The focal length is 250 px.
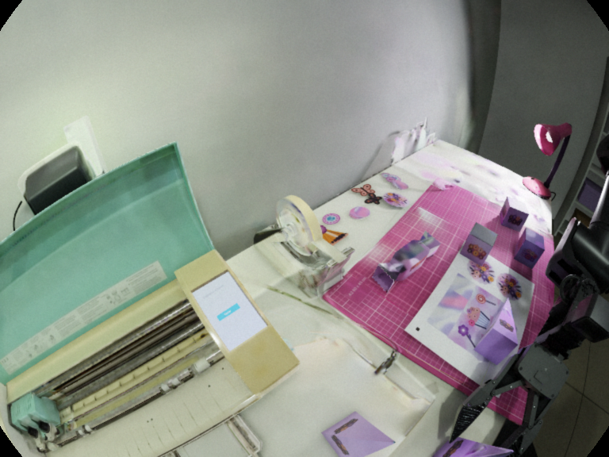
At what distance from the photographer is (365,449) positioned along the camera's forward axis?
17.4 cm

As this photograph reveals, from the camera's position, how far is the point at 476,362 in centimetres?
30.0

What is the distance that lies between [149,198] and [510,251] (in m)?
0.76

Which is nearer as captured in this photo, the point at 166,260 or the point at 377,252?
the point at 166,260

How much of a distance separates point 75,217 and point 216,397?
0.983ft

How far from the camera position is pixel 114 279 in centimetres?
29.2

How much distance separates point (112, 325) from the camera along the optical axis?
0.26 m

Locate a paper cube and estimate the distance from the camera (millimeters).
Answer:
[534, 241], 406 millimeters

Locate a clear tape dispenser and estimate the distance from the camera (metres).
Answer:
(274,247), 0.466 metres

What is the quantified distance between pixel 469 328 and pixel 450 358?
0.07m

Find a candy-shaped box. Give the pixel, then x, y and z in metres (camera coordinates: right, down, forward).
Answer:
(396, 272), at (0.161, 0.077, 0.415)

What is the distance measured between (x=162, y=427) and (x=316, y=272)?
1.107 ft

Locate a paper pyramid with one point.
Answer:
(348,443)

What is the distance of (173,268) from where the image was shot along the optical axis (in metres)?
0.35

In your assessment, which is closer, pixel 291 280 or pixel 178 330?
pixel 178 330

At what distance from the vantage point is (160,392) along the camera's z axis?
0.867 ft

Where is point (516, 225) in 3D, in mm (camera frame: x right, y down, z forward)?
(589, -8, 519)

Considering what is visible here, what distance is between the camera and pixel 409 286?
436mm

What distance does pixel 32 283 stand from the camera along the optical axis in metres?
0.20

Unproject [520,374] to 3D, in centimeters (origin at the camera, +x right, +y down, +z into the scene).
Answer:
(26.4, 17.9, 18.6)

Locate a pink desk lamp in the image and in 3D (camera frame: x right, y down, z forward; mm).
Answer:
(544, 140), at (874, -319, 571)

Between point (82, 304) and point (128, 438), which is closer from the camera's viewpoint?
point (128, 438)
